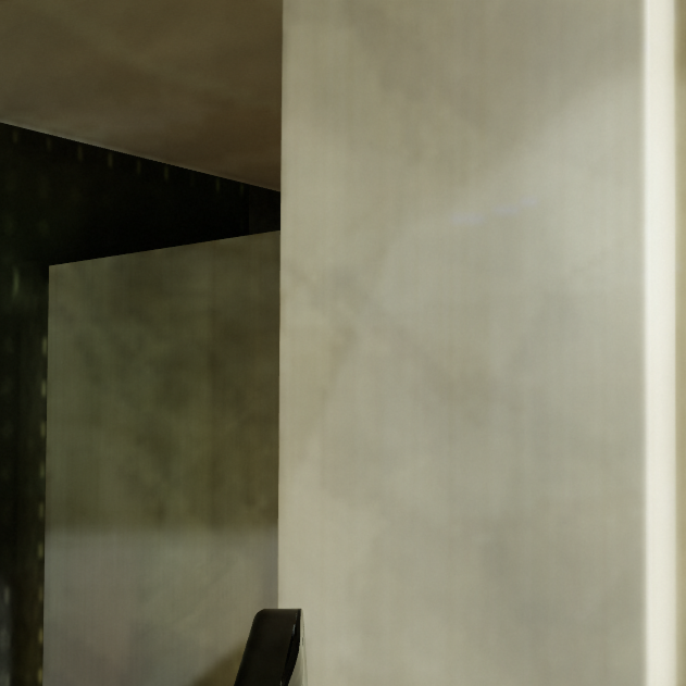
- do i go right to grab the point at (665, 612)? Format: JSON
- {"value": true}
- how far ahead along the gripper direction is the point at (665, 612)
Measure in millimeters. Format: JSON
- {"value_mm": 27}
